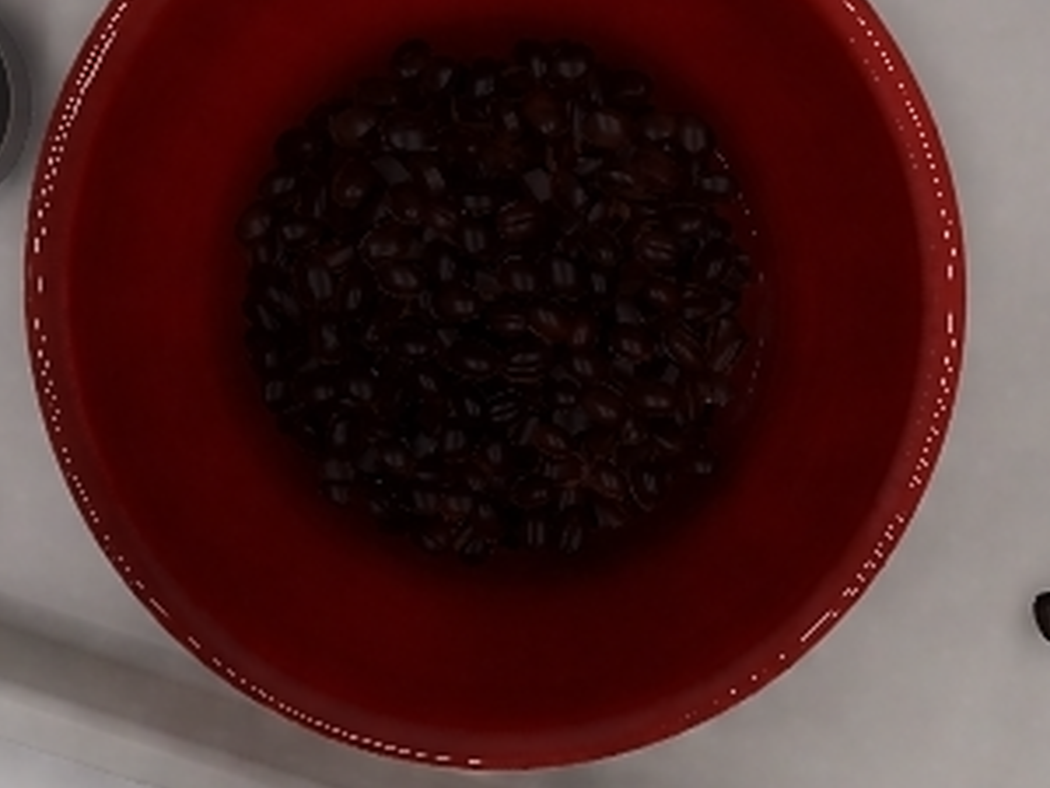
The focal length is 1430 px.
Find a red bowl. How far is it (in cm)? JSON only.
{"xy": [264, 562], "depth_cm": 27.7}
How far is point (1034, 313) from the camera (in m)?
0.30
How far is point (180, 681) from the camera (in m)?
0.31
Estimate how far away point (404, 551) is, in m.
0.30
